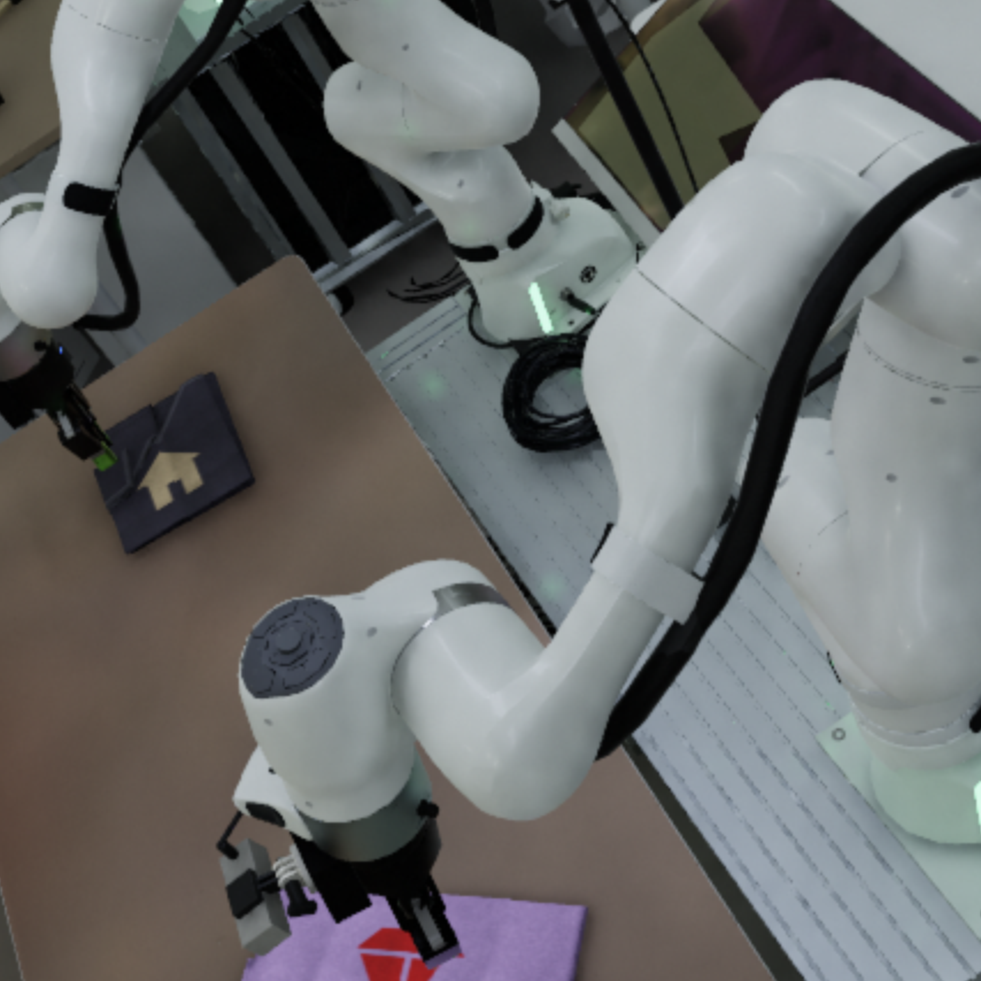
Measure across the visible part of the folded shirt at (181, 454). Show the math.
Actual size ≈ 17.6 cm
Endpoints: (103, 499), (234, 424)
Apparent size = √((234 - 103)² + (499 - 424)²) = 151 px
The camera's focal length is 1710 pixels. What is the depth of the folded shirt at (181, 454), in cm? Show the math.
Distance = focal length · actual size / apparent size = 1710 · 17.6 / 151 = 199.3 cm
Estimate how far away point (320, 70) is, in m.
3.082
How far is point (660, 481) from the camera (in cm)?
97.3
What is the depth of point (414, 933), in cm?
115.0
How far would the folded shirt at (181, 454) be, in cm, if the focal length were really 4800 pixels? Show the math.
Distance = focal length · actual size / apparent size = 4800 · 17.6 / 151 = 559.5 cm
